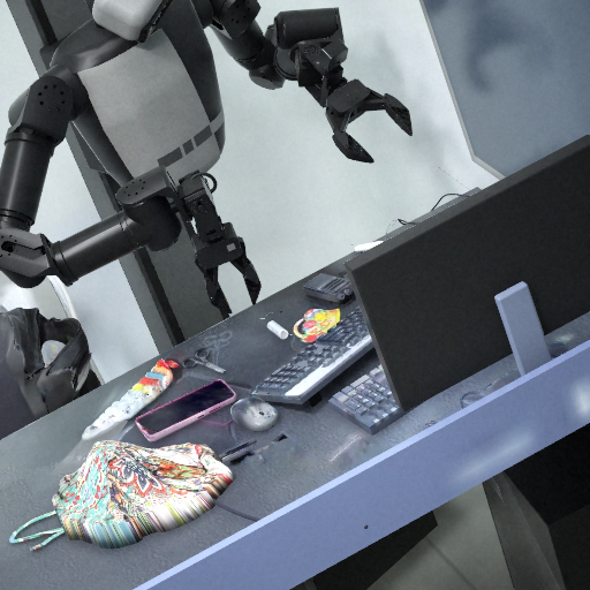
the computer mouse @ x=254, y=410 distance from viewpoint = 4.1 m
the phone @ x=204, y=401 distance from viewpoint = 4.2 m
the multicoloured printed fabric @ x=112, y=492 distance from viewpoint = 4.0 m
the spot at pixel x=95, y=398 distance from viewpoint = 4.4 m
